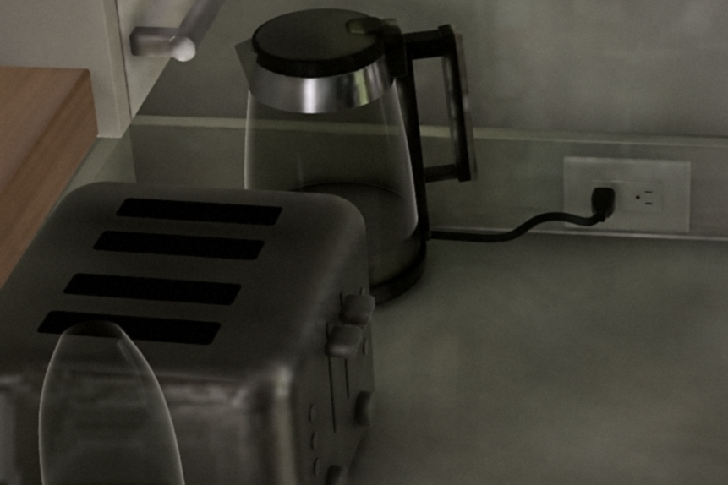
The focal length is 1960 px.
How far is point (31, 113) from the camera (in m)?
1.01
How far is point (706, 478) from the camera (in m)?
1.59
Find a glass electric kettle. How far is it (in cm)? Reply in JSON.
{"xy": [313, 95], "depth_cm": 174.0}
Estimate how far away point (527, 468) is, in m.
1.61
